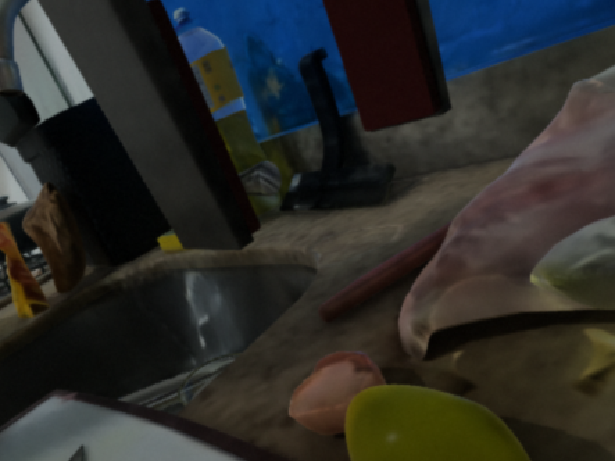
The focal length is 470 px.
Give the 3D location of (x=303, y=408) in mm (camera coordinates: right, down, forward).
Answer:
(-3, 71, 174)

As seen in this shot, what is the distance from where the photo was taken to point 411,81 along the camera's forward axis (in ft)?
0.412

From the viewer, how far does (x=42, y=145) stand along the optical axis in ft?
1.877

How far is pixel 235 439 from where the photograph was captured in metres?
0.183

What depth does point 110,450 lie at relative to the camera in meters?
0.207

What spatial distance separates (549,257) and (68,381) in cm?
55.9

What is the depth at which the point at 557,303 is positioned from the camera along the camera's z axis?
19.0 centimetres

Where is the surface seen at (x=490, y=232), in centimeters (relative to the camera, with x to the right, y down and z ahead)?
(7.8, 0.4, 21.7)

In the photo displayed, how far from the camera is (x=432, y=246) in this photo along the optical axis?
0.291m

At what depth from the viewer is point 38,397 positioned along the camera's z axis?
51.1 centimetres

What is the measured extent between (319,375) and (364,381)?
0.020 m

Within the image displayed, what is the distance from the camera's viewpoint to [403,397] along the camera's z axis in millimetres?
138

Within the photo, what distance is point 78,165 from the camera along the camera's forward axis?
0.569m

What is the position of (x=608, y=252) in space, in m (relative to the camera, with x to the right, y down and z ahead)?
(0.098, 0.010, 0.167)
